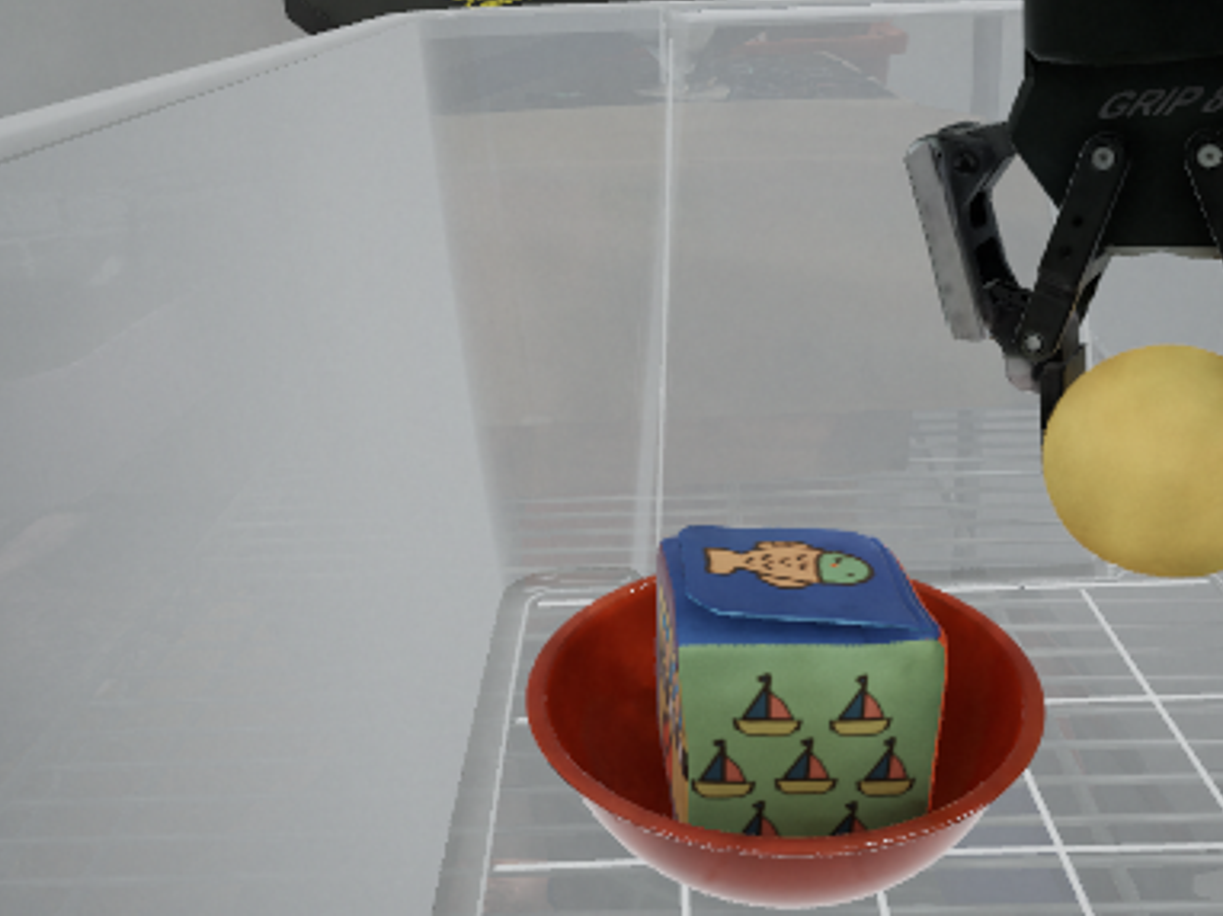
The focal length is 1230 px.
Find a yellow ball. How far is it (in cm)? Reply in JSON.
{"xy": [1125, 494], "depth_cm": 32.2}
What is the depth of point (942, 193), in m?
0.343
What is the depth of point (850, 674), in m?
0.341
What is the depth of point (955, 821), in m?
0.321
